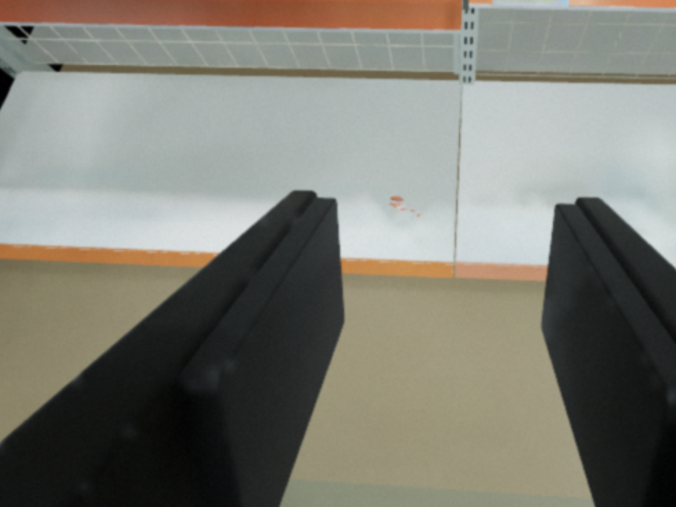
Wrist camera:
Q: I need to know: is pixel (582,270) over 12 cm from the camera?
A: no
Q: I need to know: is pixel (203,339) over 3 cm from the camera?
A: yes
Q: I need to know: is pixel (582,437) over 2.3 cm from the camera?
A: yes
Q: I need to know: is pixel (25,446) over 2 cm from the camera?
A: yes
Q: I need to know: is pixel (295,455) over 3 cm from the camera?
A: yes
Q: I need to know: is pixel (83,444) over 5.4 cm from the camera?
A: no
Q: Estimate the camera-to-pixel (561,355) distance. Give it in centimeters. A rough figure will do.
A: about 6 cm
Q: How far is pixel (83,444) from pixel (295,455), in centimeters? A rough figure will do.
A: about 3 cm
